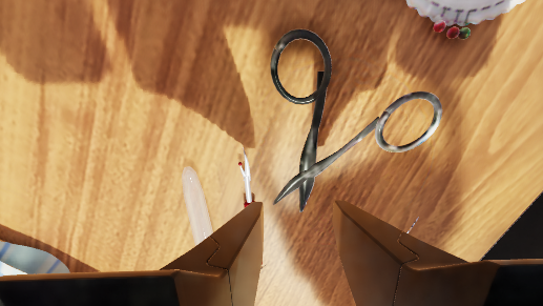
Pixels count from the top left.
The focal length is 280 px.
**Left/right offset of the translucent plastic cap located at <197, 226> with respect to the end effector?
[A] left 0.048 metres
[B] right 0.048 metres**
[A]

**Compute the left/right, up/down and forward/back components of the move to pixel <7, 243>, in the hand frame.
[A] left 0.146 metres / down 0.029 metres / forward 0.026 metres
[B] right 0.146 metres / up 0.029 metres / forward 0.026 metres
[C] left 0.146 metres / up 0.029 metres / forward 0.026 metres
[D] right 0.146 metres / down 0.029 metres / forward 0.026 metres**
[A]

**Does pixel <394, 51> appear on the left or right relative to the tool tip?
[A] right
[B] left**
[A]

**Forward distance along the tool axis, fingertips to the small metal scissors located at <308, 180>?
[A] 0.029 metres
[B] 0.054 metres
[C] 0.183 metres
[D] 0.099 metres**
[A]

**Is the tool tip left of pixel <267, 262>?
[A] Yes
[B] No**
[B]

**For the small metal scissors located at <308, 180>, what's the left/right correction for the gripper? (Unit: m)**
Right 0.007 metres

**how far forward must the claw go to be level with the translucent plastic cap located at <197, 226>
[A] 0.043 metres
[B] 0.010 metres
[C] 0.021 metres**
[C]

**Let me know the depth of pixel <394, 51>.
[A] 0.116 metres
[B] 0.062 metres**
[A]

